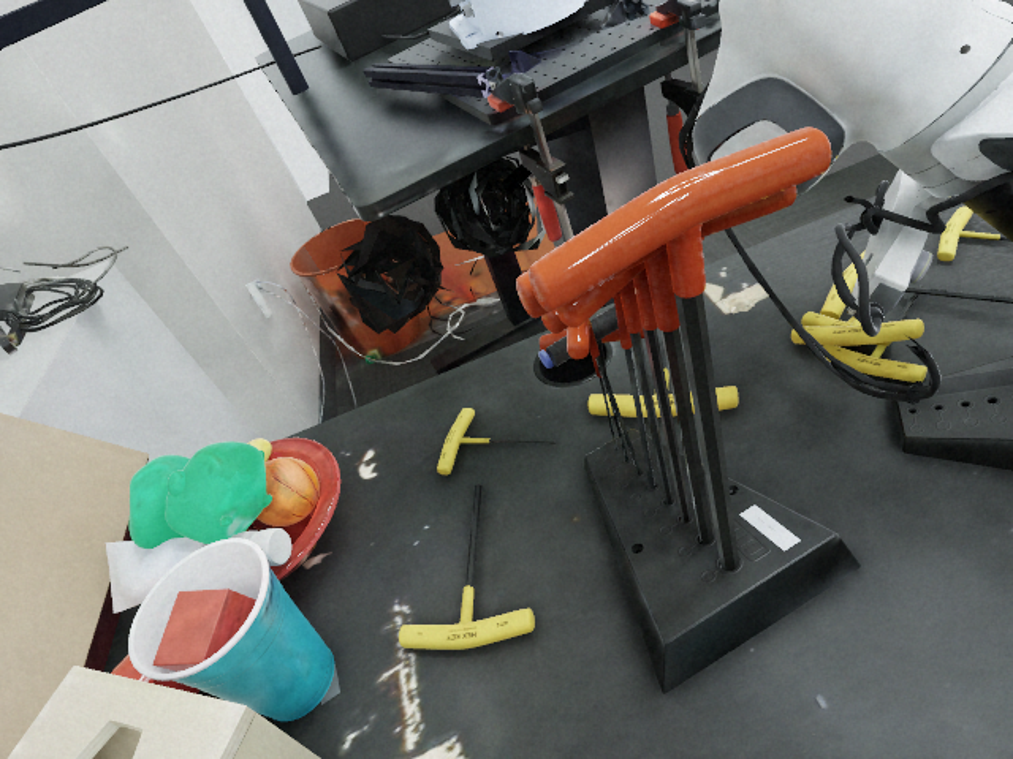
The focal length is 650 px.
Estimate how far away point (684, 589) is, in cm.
40.7
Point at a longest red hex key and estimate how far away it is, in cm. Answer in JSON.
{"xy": [607, 242], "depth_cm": 23.8}
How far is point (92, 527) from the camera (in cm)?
61.0
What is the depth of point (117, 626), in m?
0.597
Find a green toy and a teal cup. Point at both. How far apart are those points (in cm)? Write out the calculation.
Green toy: at (198, 486), depth ≈ 49.5 cm
Teal cup: at (271, 649), depth ≈ 42.0 cm
Offset in the image plane ≈ 12.5 cm
Depth offset = 49.5 − 42.0 = 7.5 cm
Total distance = √(offset in the image plane² + depth offset²) = √(12.5² + 7.5²) = 14.6 cm
